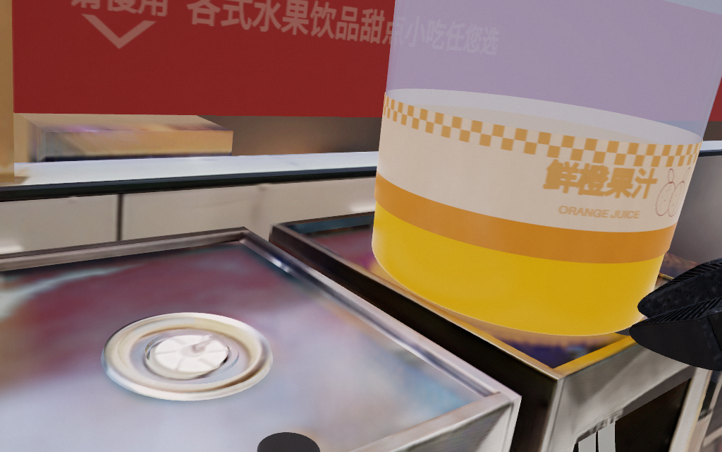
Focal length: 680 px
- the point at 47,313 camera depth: 49.1 centimeters
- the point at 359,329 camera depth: 53.2 centimeters
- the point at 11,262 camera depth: 55.2 centimeters
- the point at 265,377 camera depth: 44.7 centimeters
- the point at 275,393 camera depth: 43.1 centimeters
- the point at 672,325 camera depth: 34.6 centimeters
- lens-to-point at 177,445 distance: 36.9 centimeters
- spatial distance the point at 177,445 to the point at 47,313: 18.3 centimeters
